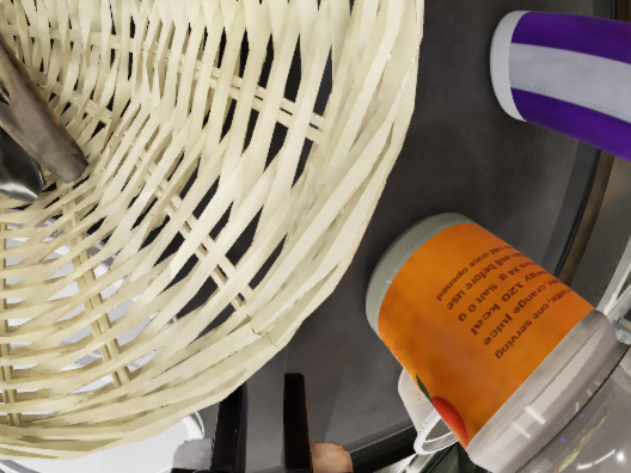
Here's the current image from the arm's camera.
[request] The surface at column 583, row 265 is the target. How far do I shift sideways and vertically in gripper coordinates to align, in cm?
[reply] 29.8 centimetres right, then 2.9 centimetres down
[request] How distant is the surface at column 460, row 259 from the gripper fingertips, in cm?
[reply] approx. 8.0 centimetres
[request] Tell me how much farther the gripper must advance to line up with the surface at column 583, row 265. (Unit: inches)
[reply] approx. 4.3 inches
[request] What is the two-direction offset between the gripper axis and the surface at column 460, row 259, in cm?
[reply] 6.2 centimetres right, then 5.1 centimetres up
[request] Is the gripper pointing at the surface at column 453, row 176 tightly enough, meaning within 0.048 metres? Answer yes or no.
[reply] no
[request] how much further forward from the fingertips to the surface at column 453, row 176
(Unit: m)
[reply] approx. 0.041 metres
